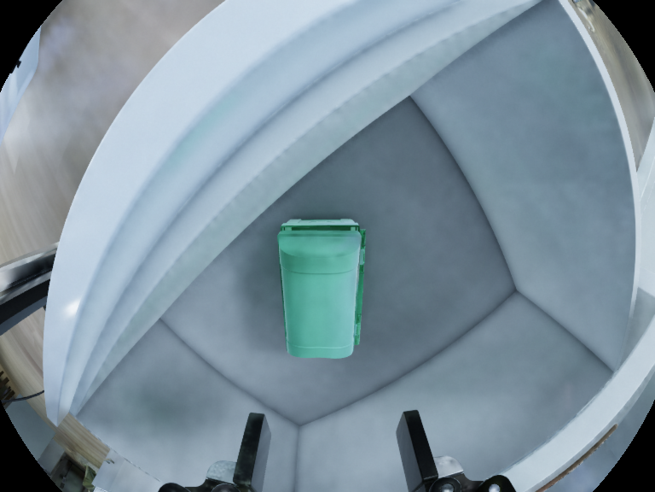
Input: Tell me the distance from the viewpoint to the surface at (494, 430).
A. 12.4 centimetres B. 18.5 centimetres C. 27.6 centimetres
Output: B
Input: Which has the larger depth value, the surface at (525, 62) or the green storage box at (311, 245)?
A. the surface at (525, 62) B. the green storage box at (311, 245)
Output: B
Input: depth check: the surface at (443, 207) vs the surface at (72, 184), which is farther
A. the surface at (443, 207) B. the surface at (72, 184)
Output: B
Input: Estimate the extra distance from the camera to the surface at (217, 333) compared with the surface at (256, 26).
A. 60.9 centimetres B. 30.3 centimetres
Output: B
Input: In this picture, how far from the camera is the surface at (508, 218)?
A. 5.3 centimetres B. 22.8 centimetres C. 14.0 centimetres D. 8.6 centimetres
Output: B
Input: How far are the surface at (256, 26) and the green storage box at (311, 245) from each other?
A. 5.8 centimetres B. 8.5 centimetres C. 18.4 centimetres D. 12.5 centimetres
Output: C
